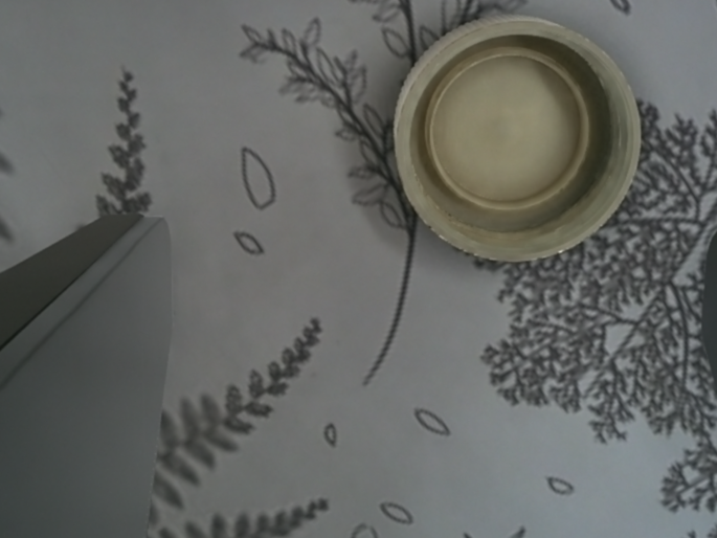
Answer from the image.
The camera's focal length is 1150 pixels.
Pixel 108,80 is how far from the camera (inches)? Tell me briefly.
Measured from the camera, pixel 108,80 is 6.1 inches away.
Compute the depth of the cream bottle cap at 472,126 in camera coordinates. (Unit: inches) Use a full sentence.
From where the picture was taken, the cream bottle cap at 472,126 is about 6.2 inches away.
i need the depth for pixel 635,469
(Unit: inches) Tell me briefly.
Looking through the camera, pixel 635,469 is about 6.8 inches away.
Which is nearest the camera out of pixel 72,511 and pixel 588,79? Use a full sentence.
The nearer to the camera, of pixel 72,511 and pixel 588,79, is pixel 72,511.
